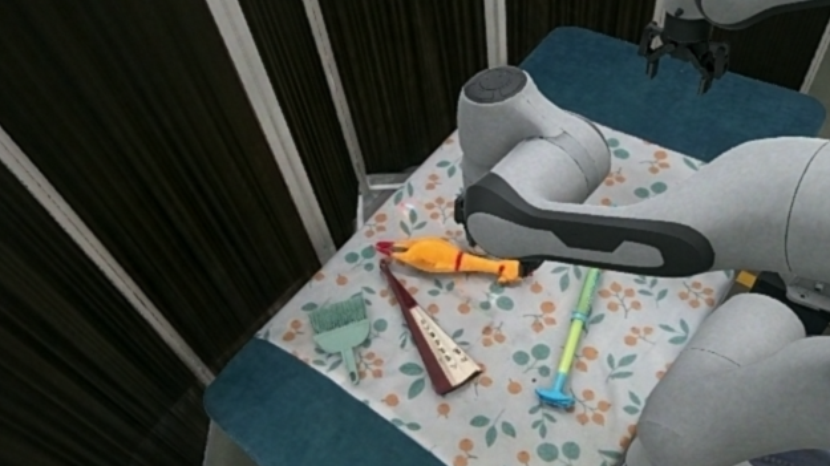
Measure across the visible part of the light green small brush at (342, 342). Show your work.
True size ≈ 9.5 cm
Opposite edges: (321, 348), (367, 337)
Apparent size = √((367 - 321)² + (348 - 337)²) = 47 px
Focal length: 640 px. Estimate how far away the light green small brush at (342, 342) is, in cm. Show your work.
Depth = focal length × true size / apparent size = 640 × 9.5 / 47 = 129.4 cm
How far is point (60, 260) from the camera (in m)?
1.319
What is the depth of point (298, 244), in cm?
185.3
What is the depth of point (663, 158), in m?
1.435
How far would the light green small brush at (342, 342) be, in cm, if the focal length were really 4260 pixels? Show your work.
Depth = focal length × true size / apparent size = 4260 × 9.5 / 47 = 861.1 cm
